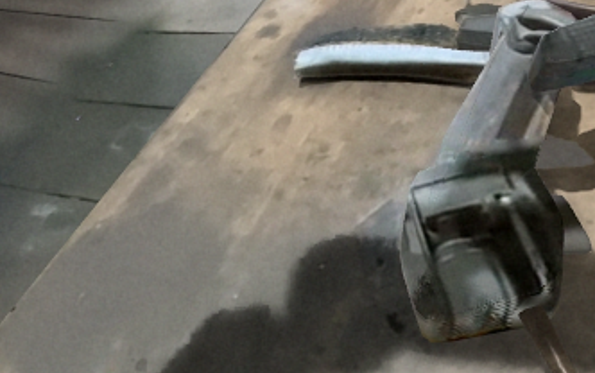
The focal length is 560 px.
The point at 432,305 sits 10.7 in from the camera.
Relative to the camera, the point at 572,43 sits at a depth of 10.4 in.
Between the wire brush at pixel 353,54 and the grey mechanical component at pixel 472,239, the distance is 8.1 in.
